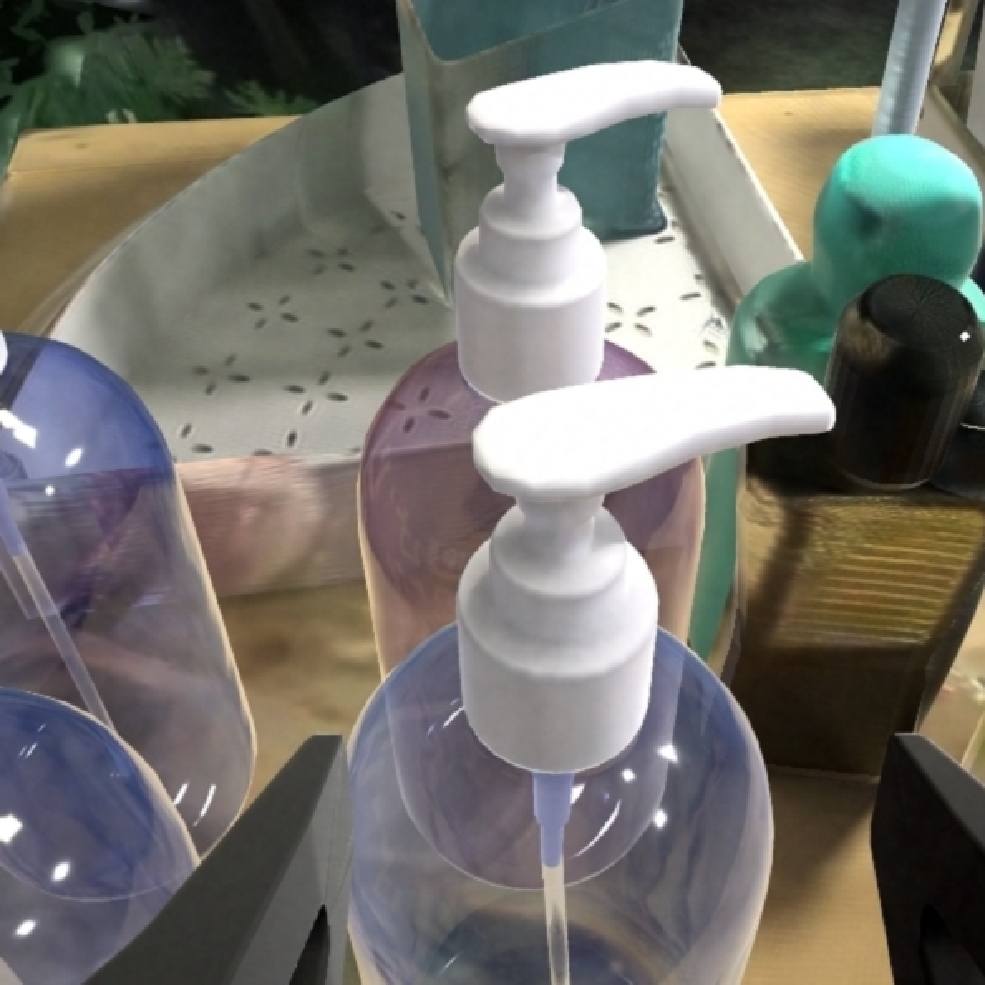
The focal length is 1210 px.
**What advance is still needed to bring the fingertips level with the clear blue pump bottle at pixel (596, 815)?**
0.036 meters forward.

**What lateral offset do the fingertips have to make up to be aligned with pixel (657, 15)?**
Around 0.037 meters to the right.

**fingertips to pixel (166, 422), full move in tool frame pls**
It's 0.132 meters to the left, 0.120 meters down and 0.277 meters forward.

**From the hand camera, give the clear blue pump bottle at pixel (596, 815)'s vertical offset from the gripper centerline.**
Jog 0.045 meters down.

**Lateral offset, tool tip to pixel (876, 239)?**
Probably 0.064 meters to the right.

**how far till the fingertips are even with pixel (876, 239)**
0.157 meters or so.

